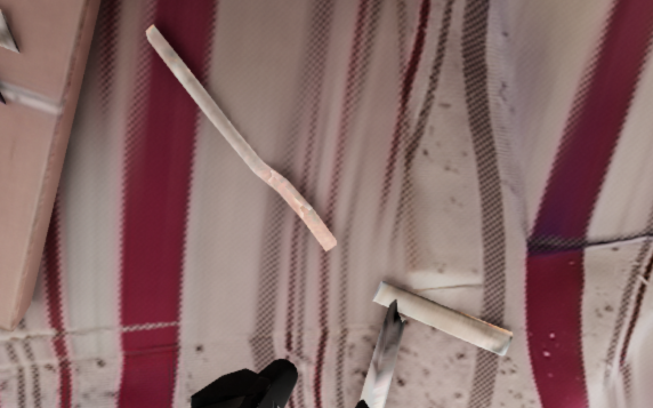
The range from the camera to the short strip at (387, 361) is 14.2 cm.
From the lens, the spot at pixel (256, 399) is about 7.8 cm away.
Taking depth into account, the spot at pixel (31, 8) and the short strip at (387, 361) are 20.5 cm apart.
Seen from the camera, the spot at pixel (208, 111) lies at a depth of 14.0 cm.
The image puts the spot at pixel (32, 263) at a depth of 13.3 cm.
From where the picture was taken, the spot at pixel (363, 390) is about 14.1 cm away.
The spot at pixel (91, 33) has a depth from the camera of 13.8 cm.
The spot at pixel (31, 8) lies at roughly 12.8 cm from the camera.
